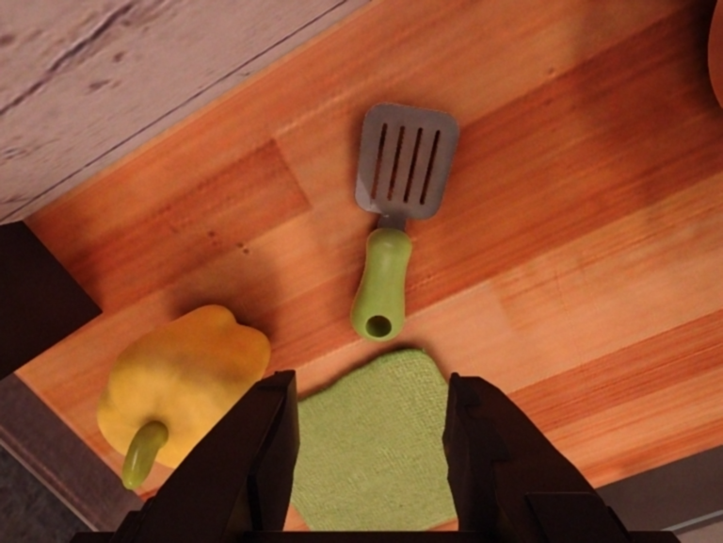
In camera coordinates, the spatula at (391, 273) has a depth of 5.2 inches.
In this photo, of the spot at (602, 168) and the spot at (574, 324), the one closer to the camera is the spot at (602, 168).
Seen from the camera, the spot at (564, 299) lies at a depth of 6.0 inches.
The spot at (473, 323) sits 6.2 inches from the camera.
